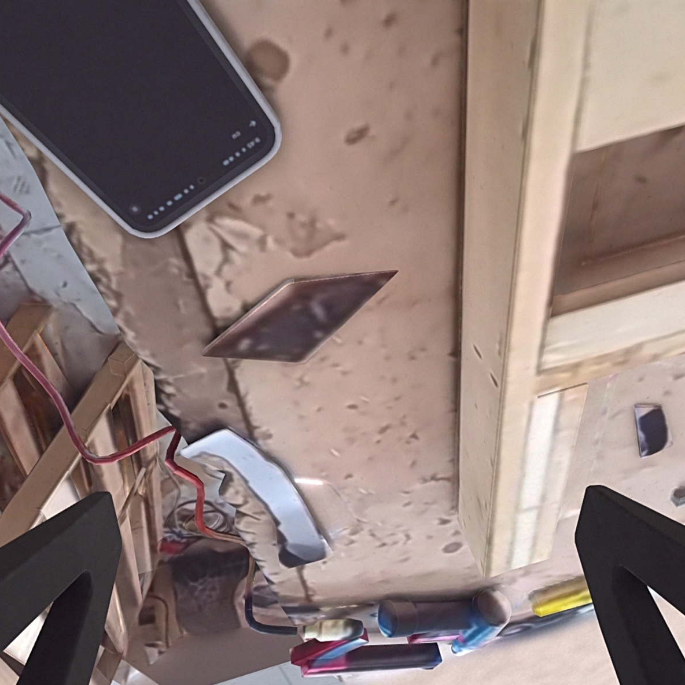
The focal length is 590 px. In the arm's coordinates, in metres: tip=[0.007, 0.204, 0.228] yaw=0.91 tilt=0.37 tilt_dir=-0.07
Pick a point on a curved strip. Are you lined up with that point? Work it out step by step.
Curved strip: pixel (297, 526)
Spot straight below the gripper: (237, 122)
Gap right in the image ≈ 0.012 m
Gap up in the image ≈ -0.334 m
Image right, in the arm's axes = (cos(yaw), sin(yaw)) = (cos(0.91), sin(0.91)) = (0.614, 0.790)
Image up, in the arm's axes = (-sin(yaw), cos(yaw)) = (-0.790, 0.614)
Move = gap right × image right + gap up × image up = 0.012 × (0.614, 0.790) + (-0.334) × (-0.790, 0.614) = (0.271, -0.196) m
Target = tip + move = (0.007, 0.204) + (0.271, -0.196) = (0.278, 0.008) m
Distance to move = √(0.271² + (-0.196)²) = 0.334 m
Lined up (within 0.02 m)? 0.334 ≥ 0.02, so no
